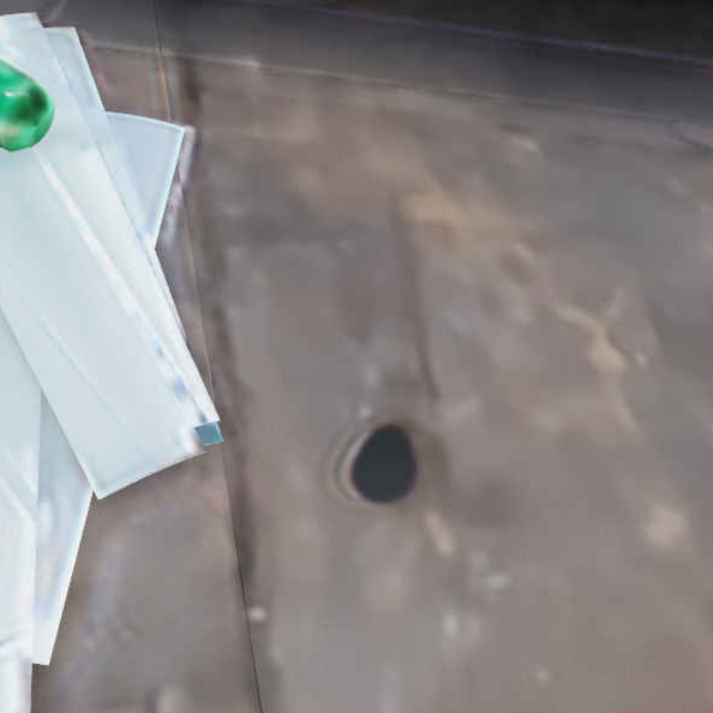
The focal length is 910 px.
Estimate the camera's range to the green handled screwdriver located at x=12, y=99.
(a) 21.6 cm (b) 43.1 cm
a
Range to point x=88, y=198?
(a) 11.1 cm (b) 22.2 cm
b
Find the depth of point x=22, y=309.
(a) 10.2 cm (b) 20.0 cm
b
How far off is point x=210, y=64 from whoever took this picture?
(a) 26.6 cm (b) 50.0 cm (c) 14.1 cm
a
So how far away from us is point x=592, y=72 in this picture?
(a) 48.0 cm (b) 29.9 cm
b
